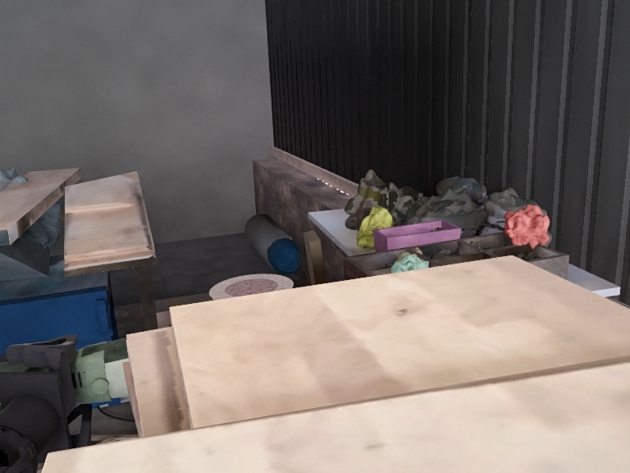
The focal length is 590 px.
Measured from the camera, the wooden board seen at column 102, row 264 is 1.45 m away.
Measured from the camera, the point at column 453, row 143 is 2.19 m away.
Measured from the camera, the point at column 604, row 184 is 1.51 m away.
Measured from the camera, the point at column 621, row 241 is 1.48 m away.
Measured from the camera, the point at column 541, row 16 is 1.66 m away.
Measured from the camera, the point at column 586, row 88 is 1.53 m away.
